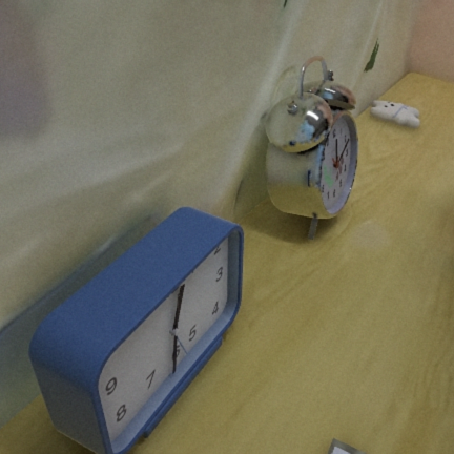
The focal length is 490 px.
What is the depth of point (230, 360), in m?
0.360
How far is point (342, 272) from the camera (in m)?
0.452
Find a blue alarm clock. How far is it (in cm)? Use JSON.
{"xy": [110, 341], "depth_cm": 23.7}
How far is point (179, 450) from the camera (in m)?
0.304
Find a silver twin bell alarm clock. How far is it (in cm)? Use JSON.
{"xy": [315, 165], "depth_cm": 42.4}
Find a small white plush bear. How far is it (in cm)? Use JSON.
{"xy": [397, 110], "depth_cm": 71.6}
